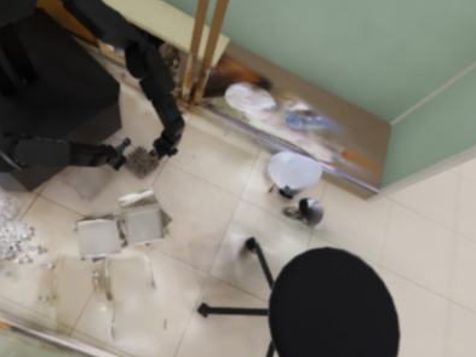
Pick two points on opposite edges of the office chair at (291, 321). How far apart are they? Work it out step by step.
Physical span: about 57.3 cm
Edges: (230, 307), (399, 348)
Apparent span = sqrt((399 - 230)^2 + (348 - 307)^2) = 174 px
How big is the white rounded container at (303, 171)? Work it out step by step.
Physical span: about 19.4 cm
Edges: (277, 186), (306, 157)
Apparent span = sqrt((306 - 277)^2 + (186 - 157)^2) = 41 px
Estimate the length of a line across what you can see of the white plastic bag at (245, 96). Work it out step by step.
Physical span: about 26.3 cm
Edges: (227, 89), (274, 109)
Apparent span = sqrt((274 - 227)^2 + (109 - 89)^2) = 51 px
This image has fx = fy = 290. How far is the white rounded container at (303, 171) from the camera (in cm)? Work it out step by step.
Distance = focal length * physical span / apparent span = 290 * 19.4 / 41 = 137.2 cm
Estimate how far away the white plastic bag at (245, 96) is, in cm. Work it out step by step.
Distance = focal length * physical span / apparent span = 290 * 26.3 / 51 = 149.5 cm
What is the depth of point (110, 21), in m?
0.92
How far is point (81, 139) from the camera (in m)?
1.20
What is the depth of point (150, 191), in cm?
127.1
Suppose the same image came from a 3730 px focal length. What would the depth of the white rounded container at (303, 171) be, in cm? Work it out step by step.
Distance = focal length * physical span / apparent span = 3730 * 19.4 / 41 = 1764.9 cm
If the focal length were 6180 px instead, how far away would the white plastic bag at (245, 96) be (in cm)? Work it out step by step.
Distance = focal length * physical span / apparent span = 6180 * 26.3 / 51 = 3186.9 cm
